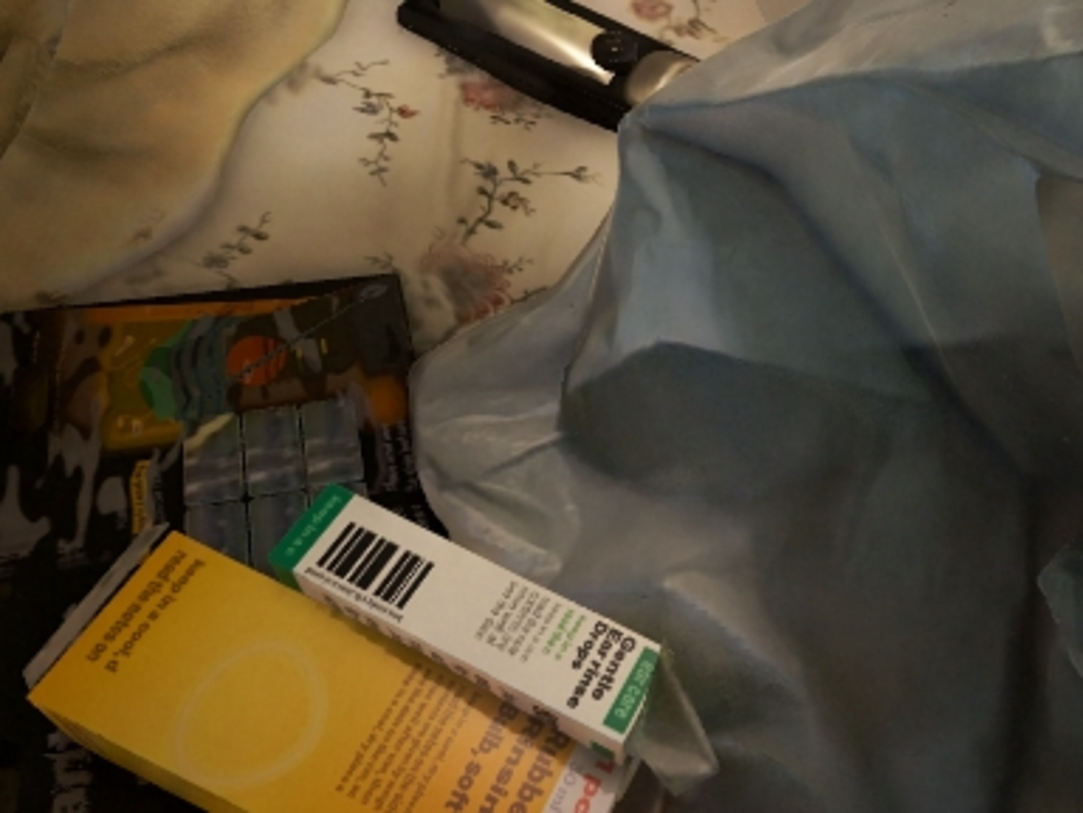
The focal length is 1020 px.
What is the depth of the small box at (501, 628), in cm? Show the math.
True size ≈ 12.0 cm
Opposite edges: (310, 505), (718, 769)
Apparent size = √((718 - 310)² + (769 - 505)²) = 486 px
Distance from the camera = focal length × true size / apparent size = 1020 × 12.0 / 486 = 25.2 cm
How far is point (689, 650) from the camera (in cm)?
26.2
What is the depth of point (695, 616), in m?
0.259
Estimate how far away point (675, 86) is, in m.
0.307
